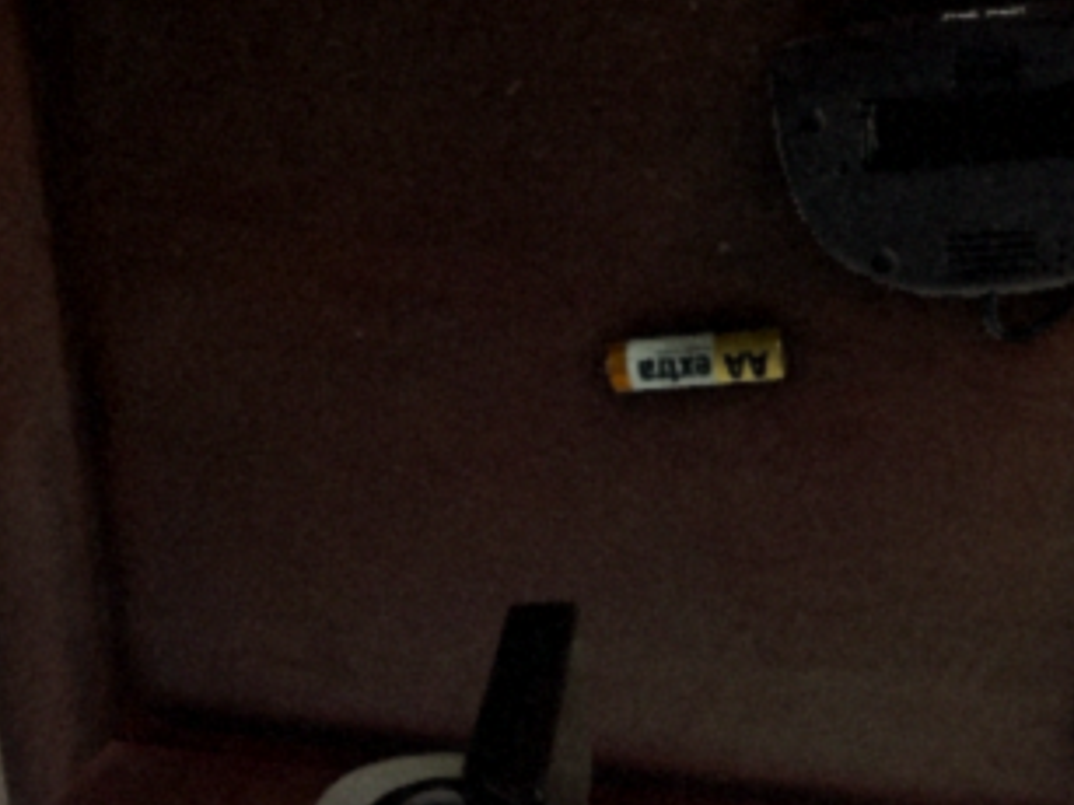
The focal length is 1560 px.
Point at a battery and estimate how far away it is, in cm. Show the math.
Position in the image: (760, 348)
Endpoints: (605, 367), (782, 352)
Apparent size = √((782 − 605)² + (367 − 352)²) = 178 px
Actual size ≈ 5.0 cm
Distance = focal length × actual size / apparent size = 1560 × 5.0 / 178 = 43.8 cm
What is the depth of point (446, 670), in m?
0.510
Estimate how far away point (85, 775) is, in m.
0.521
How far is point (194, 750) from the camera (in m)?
0.523
